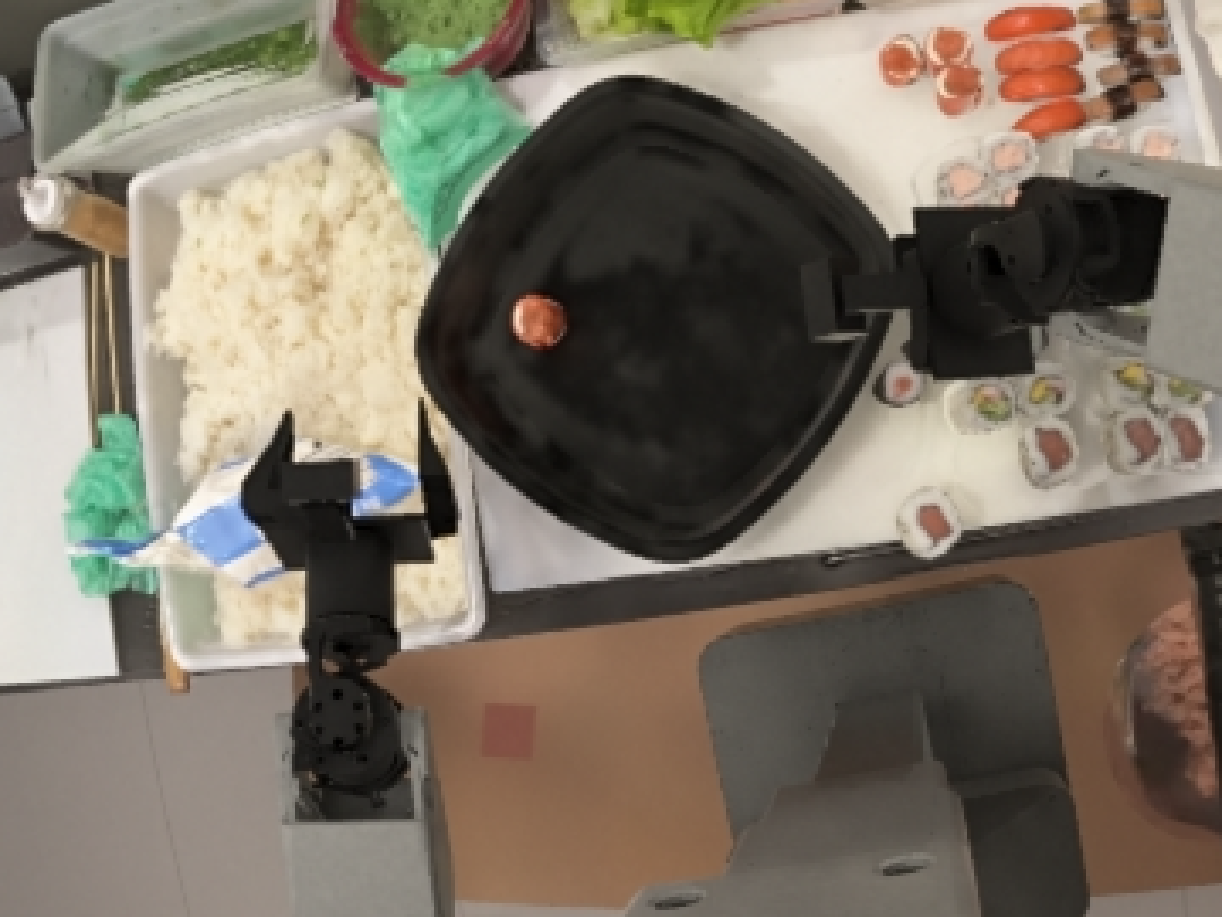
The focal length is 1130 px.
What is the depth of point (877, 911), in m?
0.48
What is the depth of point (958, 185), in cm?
77.7
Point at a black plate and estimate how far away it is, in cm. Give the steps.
Location: (745, 399)
Edge pixels: (526, 497), (783, 136)
Span in pixels = sqrt((783 - 526)^2 + (497 - 136)^2) = 443 px
Physical span ≈ 31.2 cm
Depth = focal length * physical span / span in pixels = 1130 * 31.2 / 443 = 79.6 cm
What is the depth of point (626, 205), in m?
0.84
